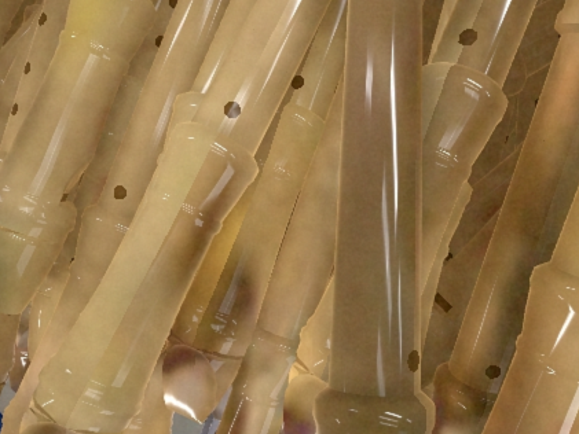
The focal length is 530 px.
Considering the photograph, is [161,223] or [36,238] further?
[36,238]

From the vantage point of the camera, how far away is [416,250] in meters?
0.129

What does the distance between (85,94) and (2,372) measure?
12.5 cm

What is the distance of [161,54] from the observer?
0.204 m

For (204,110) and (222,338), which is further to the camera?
(222,338)

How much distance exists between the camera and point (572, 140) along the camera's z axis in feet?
0.529

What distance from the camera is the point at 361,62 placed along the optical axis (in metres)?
0.136

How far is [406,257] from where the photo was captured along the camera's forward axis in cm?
12.6

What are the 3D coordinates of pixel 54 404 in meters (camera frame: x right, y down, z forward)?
(-0.069, 0.055, 0.154)

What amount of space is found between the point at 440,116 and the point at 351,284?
5.8 cm

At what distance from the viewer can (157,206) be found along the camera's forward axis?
165mm

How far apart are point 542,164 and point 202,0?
0.432 feet

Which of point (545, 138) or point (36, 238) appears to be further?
point (36, 238)

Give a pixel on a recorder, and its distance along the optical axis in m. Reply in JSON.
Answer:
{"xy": [370, 420], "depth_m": 0.115}

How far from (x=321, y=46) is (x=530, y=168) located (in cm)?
8.9

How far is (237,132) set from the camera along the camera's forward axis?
16.8 cm

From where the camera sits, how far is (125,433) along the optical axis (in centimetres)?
20.6

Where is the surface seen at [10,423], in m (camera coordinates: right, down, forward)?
(-0.105, 0.078, 0.200)
